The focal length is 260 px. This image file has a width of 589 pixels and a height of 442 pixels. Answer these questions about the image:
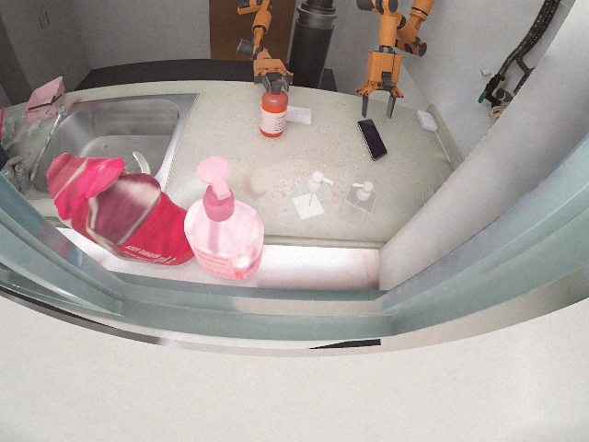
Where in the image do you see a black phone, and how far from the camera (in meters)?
(373, 137), 0.748 meters

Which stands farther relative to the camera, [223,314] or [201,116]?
[201,116]

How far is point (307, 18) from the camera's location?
78.1 centimetres

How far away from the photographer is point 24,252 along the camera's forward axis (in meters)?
0.14

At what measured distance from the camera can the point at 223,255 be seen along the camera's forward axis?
0.34 metres

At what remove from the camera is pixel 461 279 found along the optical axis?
0.22 metres

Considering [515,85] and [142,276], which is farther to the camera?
[515,85]

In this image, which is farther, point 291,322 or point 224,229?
point 291,322

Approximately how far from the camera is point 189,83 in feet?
2.62

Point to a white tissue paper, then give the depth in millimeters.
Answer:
(296, 112), 765 millimeters

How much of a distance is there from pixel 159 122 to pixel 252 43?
42.7 cm

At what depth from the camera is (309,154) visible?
689 mm

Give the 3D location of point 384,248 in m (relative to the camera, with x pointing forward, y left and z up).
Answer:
(0.494, -0.176, -0.053)

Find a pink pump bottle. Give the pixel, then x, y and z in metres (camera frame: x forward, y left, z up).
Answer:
[241, 250], at (0.327, 0.067, -0.037)

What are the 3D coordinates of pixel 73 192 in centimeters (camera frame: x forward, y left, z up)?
(22.3, 25.1, 3.2)

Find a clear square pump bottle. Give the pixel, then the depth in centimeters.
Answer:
(303, 204), 53.9 centimeters

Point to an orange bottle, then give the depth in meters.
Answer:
(272, 109), 0.608 meters

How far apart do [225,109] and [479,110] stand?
2.634 feet

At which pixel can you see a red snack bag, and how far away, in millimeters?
(132,221), 276 millimeters

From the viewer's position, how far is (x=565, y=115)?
12.3 cm

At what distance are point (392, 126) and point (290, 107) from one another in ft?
1.16

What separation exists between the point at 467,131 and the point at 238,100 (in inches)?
29.77

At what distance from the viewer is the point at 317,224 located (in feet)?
1.92
